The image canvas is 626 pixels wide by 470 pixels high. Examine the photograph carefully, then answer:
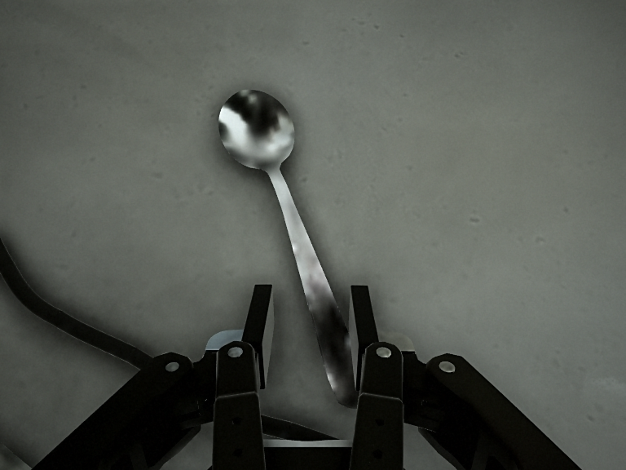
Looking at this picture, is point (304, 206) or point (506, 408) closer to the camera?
point (506, 408)

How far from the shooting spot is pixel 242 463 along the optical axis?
0.10 m

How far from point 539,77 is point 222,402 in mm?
228

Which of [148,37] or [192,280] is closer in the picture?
[192,280]

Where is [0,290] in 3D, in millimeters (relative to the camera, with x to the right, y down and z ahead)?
(-141, 25, 199)

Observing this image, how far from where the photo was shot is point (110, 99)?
23.3cm

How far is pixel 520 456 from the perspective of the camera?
0.10 meters

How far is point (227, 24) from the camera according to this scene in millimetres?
249

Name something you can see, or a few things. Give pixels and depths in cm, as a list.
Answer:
- metal spoon (250, 119): 22.4 cm

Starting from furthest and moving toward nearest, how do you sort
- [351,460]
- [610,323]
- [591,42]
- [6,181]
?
1. [591,42]
2. [6,181]
3. [610,323]
4. [351,460]

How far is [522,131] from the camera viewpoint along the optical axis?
0.22 meters

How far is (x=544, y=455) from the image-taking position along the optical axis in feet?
0.34

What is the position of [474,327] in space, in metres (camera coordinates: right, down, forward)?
(0.070, 0.040, 0.191)

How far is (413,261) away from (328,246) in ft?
0.13

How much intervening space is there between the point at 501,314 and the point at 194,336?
0.14 metres

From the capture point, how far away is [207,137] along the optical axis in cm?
22.5

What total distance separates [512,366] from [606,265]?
0.07m

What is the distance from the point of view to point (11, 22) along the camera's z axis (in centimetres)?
25.1
